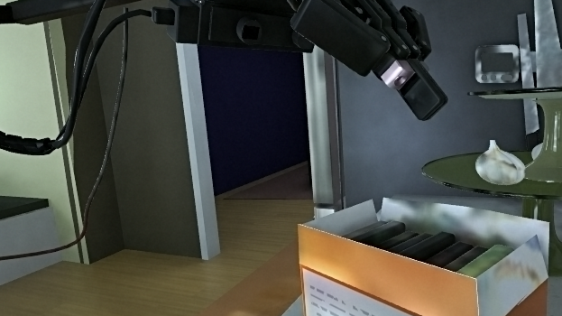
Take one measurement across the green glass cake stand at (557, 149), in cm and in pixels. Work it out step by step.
Physical size ≈ 9.5 cm
Endpoints: (557, 98), (557, 182)
Size in pixels = 182 - 98 = 84 px
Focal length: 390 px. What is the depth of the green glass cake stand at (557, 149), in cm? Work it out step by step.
Depth = focal length × physical size / size in pixels = 390 × 9.5 / 84 = 44.1 cm
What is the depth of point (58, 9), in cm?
55.6
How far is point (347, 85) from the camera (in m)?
0.85
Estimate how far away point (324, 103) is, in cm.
89.8
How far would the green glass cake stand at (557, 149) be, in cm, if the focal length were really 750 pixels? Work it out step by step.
Depth = focal length × physical size / size in pixels = 750 × 9.5 / 84 = 84.8 cm
